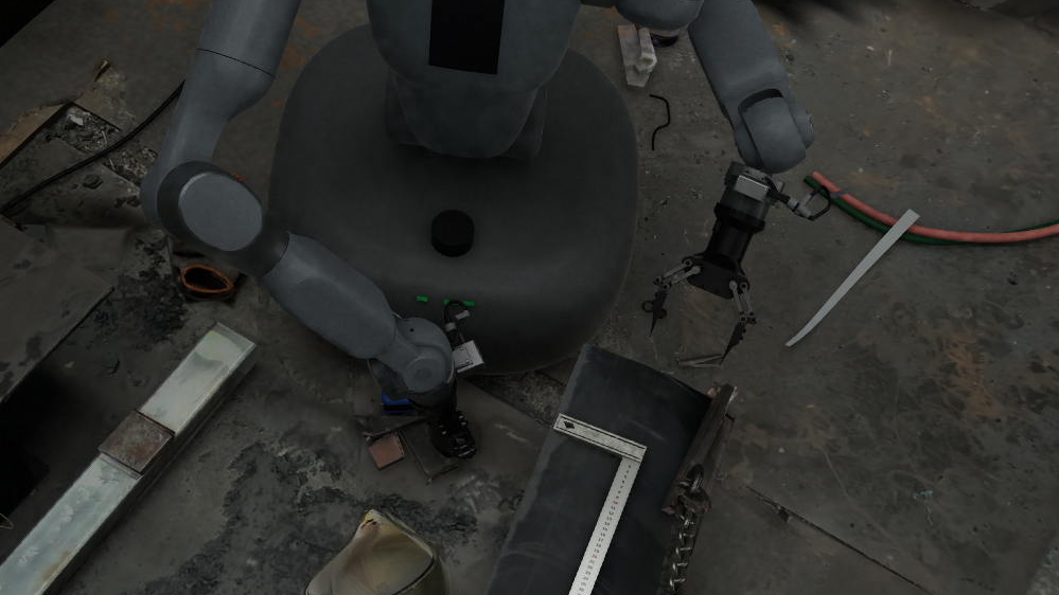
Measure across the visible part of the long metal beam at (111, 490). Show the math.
Physical size ≈ 8.4 cm
Endpoints: (84, 468), (132, 508)
Size in pixels = √((132 − 84)² + (508 − 468)²) = 62 px
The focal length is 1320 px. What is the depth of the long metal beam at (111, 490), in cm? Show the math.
Depth = focal length × physical size / size in pixels = 1320 × 8.4 / 62 = 178.8 cm
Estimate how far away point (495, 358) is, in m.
1.963
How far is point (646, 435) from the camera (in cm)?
178.2
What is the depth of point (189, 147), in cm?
146.4
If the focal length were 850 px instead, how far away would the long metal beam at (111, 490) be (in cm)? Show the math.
Depth = focal length × physical size / size in pixels = 850 × 8.4 / 62 = 115.2 cm
